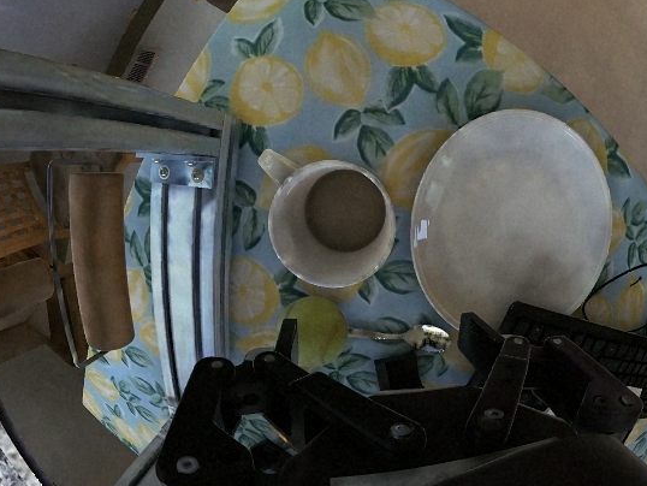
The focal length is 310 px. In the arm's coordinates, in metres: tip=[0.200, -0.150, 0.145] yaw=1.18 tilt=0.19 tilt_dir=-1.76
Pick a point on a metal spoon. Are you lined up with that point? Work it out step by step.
Metal spoon: at (441, 342)
Going straight down, the gripper lands at: (378, 259)
Gap right in the image ≈ 0.069 m
Gap up in the image ≈ -0.082 m
Image right, in the arm's axes = (cos(yaw), sin(yaw)) = (cos(1.18), sin(1.18)) = (0.381, 0.925)
Image up, in the arm's axes = (-sin(yaw), cos(yaw)) = (-0.925, 0.381)
Move = gap right × image right + gap up × image up = 0.069 × (0.381, 0.925) + (-0.082) × (-0.925, 0.381) = (0.102, 0.033) m
Target = tip + move = (0.200, -0.150) + (0.102, 0.033) = (0.302, -0.117) m
Length of the move = √(0.102² + 0.033²) = 0.107 m
Lined up (within 0.02 m)? 0.107 ≥ 0.02, so no
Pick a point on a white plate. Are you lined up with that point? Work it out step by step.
White plate: at (546, 214)
Going straight down, the gripper lands at: (378, 259)
Gap right in the image ≈ 0.170 m
Gap up in the image ≈ 0.050 m
Image right, in the arm's axes = (cos(yaw), sin(yaw)) = (cos(1.18), sin(1.18)) = (0.381, 0.925)
Image up, in the arm's axes = (-sin(yaw), cos(yaw)) = (-0.925, 0.381)
Move = gap right × image right + gap up × image up = 0.170 × (0.381, 0.925) + 0.050 × (-0.925, 0.381) = (0.019, 0.176) m
Target = tip + move = (0.200, -0.150) + (0.019, 0.176) = (0.219, 0.026) m
Length of the move = √(0.019² + 0.176²) = 0.177 m
Lined up (within 0.02 m)? 0.177 ≥ 0.02, so no
